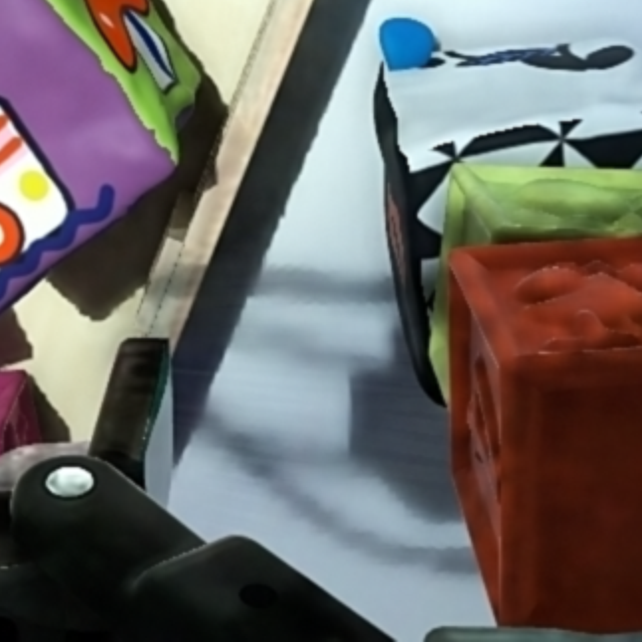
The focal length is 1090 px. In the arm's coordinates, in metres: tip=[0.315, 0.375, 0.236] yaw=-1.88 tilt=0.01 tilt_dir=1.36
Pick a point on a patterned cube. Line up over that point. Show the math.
Patterned cube: pixel (599, 122)
Where the gripper would land: (358, 110)
Error right in the picture ≈ 0.052 m
Error up in the picture ≈ 0.015 m
Picture right, in the arm's axes = (cos(yaw), sin(yaw)) = (cos(-1.88), sin(-1.88)) = (-0.304, -0.953)
Picture up, in the arm's axes = (-sin(yaw), cos(yaw)) = (0.953, -0.304)
Move = error right * picture right + error up * picture up = 0.052 * (-0.304, -0.953) + 0.015 * (0.953, -0.304) = (-0.002, -0.054) m
New position = tip + move = (0.315, 0.375) + (-0.002, -0.054) = (0.313, 0.321) m
Distance to move = sqrt((-0.002)^2 + (-0.054)^2) = 0.054 m
Lined up to begin with (within 0.02 m)? 0.054 >= 0.02, so no
